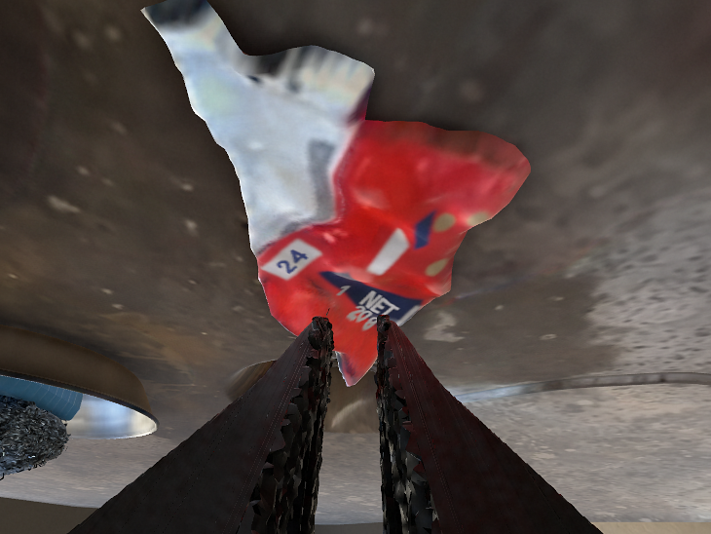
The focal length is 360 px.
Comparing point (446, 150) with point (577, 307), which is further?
point (577, 307)

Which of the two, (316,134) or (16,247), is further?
(16,247)

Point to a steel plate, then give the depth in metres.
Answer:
[119, 407], 0.274 metres

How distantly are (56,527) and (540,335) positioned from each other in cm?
125.5

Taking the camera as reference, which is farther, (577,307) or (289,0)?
(577,307)

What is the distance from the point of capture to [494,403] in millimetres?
252

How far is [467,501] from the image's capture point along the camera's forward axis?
3.8 centimetres

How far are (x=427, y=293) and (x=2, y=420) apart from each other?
0.233 metres

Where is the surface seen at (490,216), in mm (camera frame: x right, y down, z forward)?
(38, -14, 99)

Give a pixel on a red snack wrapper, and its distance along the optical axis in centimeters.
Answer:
(376,250), 11.7 centimeters

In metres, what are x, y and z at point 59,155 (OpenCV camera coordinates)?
(-0.082, -0.031, 0.099)

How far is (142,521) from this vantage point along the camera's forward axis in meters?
0.035

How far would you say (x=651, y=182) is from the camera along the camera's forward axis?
91 millimetres

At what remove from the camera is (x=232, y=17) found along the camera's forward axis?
0.069 m

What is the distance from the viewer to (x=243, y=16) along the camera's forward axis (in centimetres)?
6.8

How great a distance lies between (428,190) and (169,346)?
181mm

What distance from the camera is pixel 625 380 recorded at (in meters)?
0.186

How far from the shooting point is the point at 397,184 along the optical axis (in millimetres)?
93

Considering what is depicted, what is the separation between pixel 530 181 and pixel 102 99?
10.9 cm
